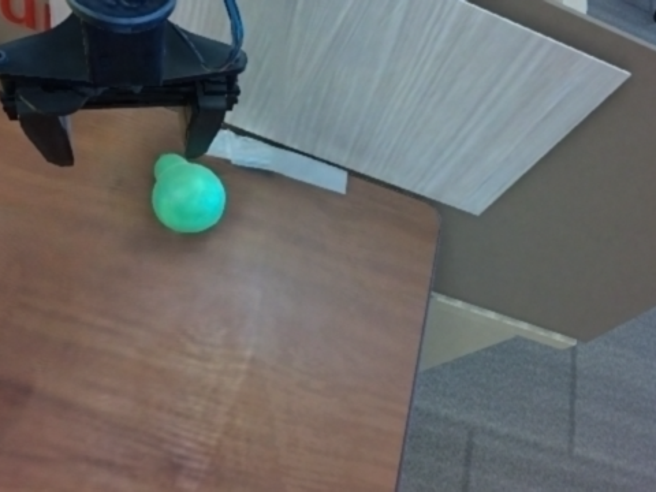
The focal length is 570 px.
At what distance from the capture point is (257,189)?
372 mm

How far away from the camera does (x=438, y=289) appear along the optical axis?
50.8cm

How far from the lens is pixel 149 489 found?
291 mm

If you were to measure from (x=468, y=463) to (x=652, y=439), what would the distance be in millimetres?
486

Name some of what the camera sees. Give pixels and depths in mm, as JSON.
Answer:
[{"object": "green toy", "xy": [190, 198], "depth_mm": 313}]

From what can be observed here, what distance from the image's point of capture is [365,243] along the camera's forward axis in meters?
0.38

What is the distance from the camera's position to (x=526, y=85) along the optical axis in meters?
0.31

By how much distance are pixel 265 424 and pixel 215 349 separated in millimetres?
51

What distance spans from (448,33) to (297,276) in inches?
6.51

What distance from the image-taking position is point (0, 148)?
13.06 inches

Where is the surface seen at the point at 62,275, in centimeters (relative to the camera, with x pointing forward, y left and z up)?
(31.6, 14.8, -1.6)

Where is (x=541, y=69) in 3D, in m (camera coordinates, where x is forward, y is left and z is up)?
(0.300, -0.112, 0.093)

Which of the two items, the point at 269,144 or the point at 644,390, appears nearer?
the point at 269,144

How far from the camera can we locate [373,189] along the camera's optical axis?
0.40 metres

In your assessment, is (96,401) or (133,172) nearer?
(96,401)

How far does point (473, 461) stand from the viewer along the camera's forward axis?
1172 mm

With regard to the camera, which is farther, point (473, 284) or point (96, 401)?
point (473, 284)

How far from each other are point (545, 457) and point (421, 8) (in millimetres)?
1177
